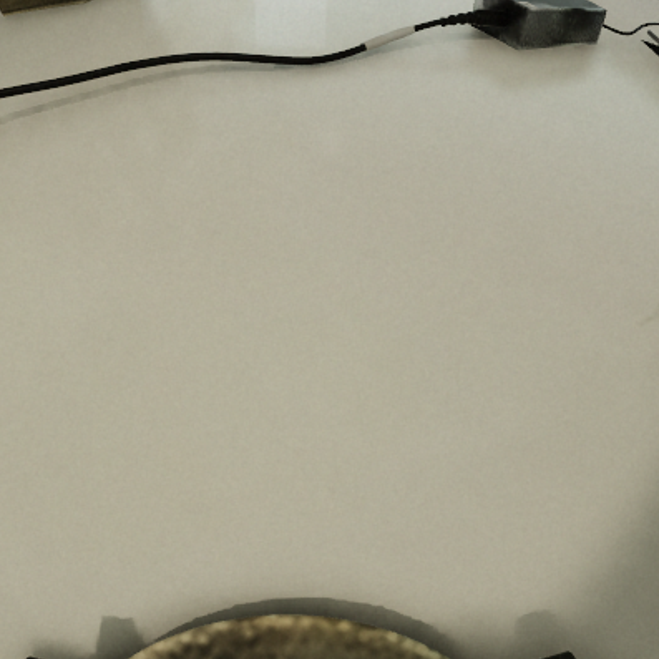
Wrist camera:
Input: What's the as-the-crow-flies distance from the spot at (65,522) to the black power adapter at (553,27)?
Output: 379 millimeters
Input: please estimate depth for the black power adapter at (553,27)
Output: 275 millimeters
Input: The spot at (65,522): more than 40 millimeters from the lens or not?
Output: Yes
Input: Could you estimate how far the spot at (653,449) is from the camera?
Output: 120 millimeters
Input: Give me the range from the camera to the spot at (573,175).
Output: 194 millimeters
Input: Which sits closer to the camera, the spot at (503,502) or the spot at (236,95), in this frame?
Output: The spot at (503,502)
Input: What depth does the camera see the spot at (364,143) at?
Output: 195 millimeters
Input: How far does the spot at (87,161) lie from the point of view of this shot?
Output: 183 millimeters
